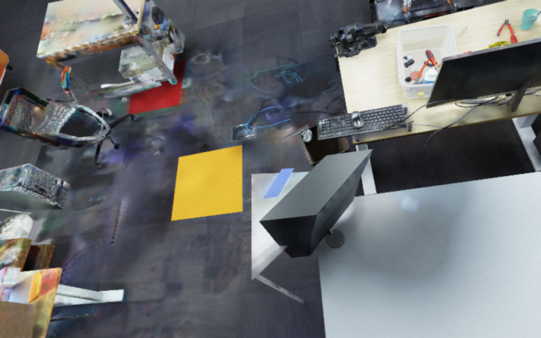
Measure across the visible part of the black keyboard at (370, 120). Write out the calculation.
Physical size ≈ 44.3 cm
Edge pixels: (317, 130), (405, 115)
Apparent size = √((405 − 317)² + (130 − 115)²) = 89 px
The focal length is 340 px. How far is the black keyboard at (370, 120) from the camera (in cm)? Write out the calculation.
Depth = focal length × physical size / apparent size = 340 × 44.3 / 89 = 169.2 cm
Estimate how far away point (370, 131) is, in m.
1.720
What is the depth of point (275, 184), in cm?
158.3
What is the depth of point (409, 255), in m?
1.472
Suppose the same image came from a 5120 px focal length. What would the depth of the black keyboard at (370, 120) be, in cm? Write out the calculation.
Depth = focal length × physical size / apparent size = 5120 × 44.3 / 89 = 2548.5 cm
